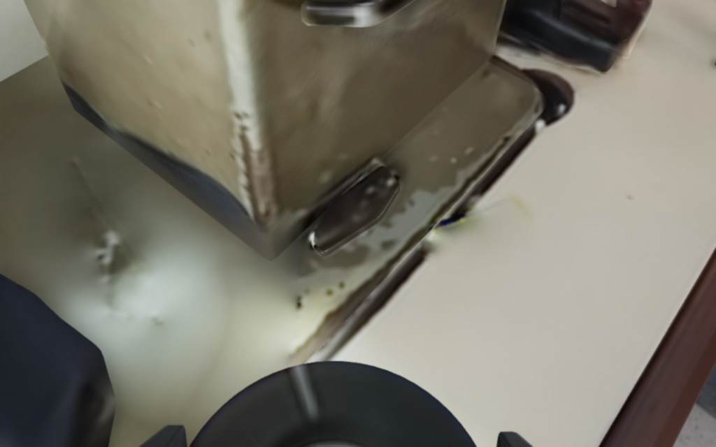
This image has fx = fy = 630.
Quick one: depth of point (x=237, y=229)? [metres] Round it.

Looks like 0.22 m.

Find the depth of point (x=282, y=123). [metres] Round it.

Depth: 0.17 m.

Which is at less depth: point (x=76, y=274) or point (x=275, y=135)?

I'd say point (x=275, y=135).

